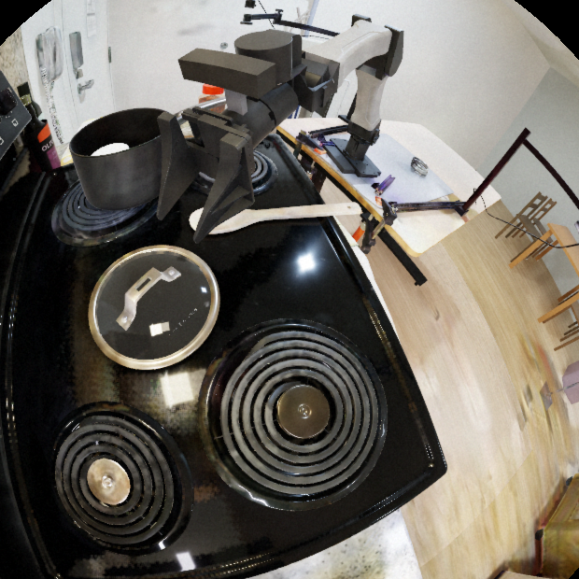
Q1. What distance is there between the point at 154,560 and the wooden spoon @ 278,214, in cm? Answer in JSON.
A1. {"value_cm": 51.0}

Q2. How much farther than the wooden spoon @ 278,214 is the point at 390,163 from the camera, in cm? Answer in JSON.
A2. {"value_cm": 39.4}

Q3. Which is closer: the point at 463,404, the point at 154,560? Answer in JSON.
A3. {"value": "point at 154,560"}

Q4. Compared to the point at 289,34, how much farther from the lens is the point at 449,302, in cm? Answer in JSON.
A4. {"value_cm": 154.7}

Q5. closer one? the point at 12,301 / the point at 445,160
Answer in JSON.
A5. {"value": "point at 12,301"}

Q6. Report the point-to-point distance between the point at 390,163 and the point at 289,34. Answer in cm. Answer in JSON.
A6. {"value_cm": 74.4}

